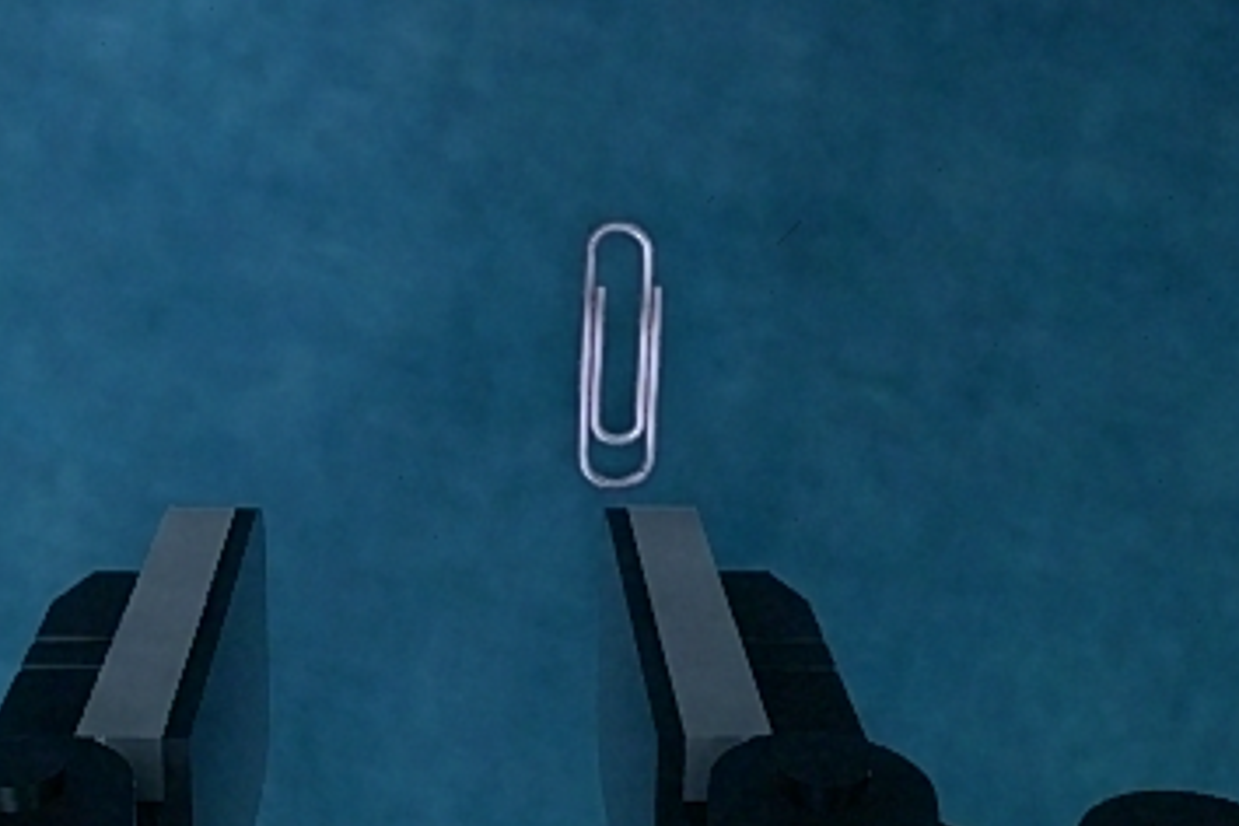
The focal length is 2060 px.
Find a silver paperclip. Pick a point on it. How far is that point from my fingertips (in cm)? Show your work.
Where the fingertips would meet: at (432, 666), depth: about 14.9 cm
Silver paperclip: at (645, 365), depth: about 21.0 cm
Forward = object depth - fingertip depth = 21.0 - 14.9 = 6.1 cm
Right of the fingertips: about 2.1 cm
Down from the fingertips: about -1.7 cm
Total distance = sqrt(forward^2 + right^2 + down^2) = sqrt(6.1^2 + 2.1^2 + (-1.7)^2) = 6.7 cm
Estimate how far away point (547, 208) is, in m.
0.209
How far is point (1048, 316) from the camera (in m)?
0.211
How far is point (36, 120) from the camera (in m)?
0.207
